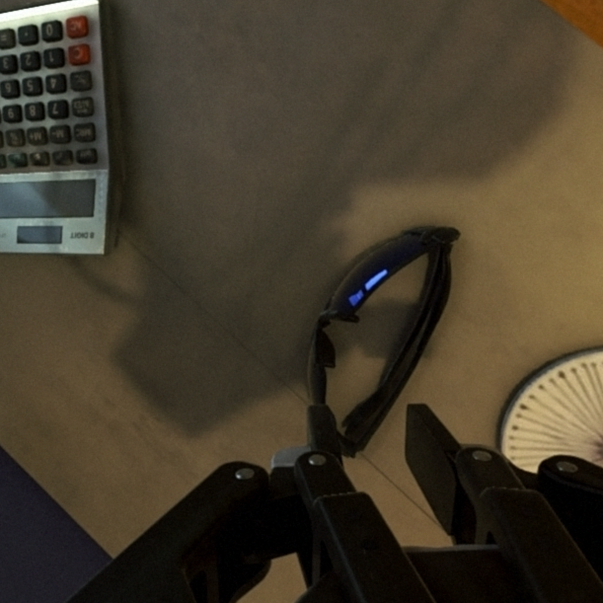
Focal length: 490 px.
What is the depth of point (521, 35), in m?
0.21
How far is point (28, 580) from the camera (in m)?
0.36
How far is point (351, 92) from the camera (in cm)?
24.5
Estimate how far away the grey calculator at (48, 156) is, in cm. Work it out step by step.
True size ~ 14.4 cm
Edges: (39, 1), (55, 255)
Apparent size = sqrt((55 - 39)**2 + (255 - 1)**2) = 255 px
Distance from the camera = focal length * true size / apparent size = 490 * 14.4 / 255 = 27.7 cm
